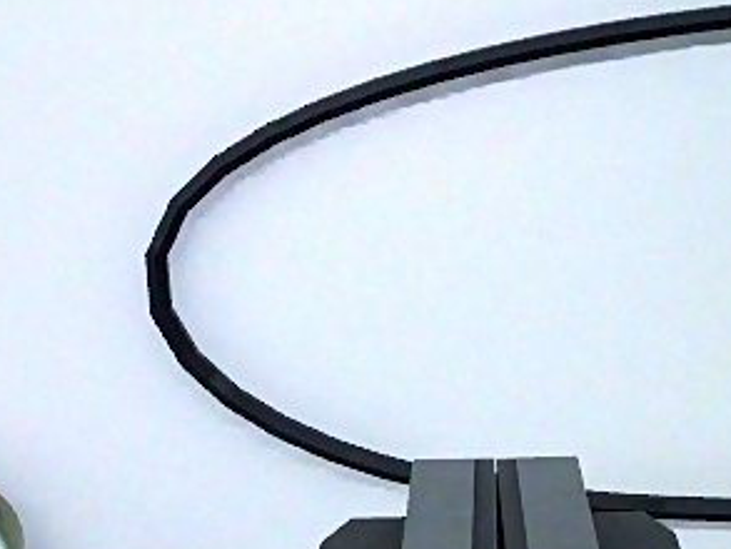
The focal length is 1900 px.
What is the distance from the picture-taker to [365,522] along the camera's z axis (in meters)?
0.15

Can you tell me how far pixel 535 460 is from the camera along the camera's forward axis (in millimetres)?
153

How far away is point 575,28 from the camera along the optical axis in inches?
9.71

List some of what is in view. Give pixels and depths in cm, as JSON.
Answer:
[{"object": "black cable", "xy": [248, 153], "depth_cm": 25.2}]

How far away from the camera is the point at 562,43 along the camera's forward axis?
0.806 feet

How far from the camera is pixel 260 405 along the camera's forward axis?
0.26 meters

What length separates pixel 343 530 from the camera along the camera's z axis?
15.1cm

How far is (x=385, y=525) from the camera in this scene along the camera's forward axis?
0.498 ft
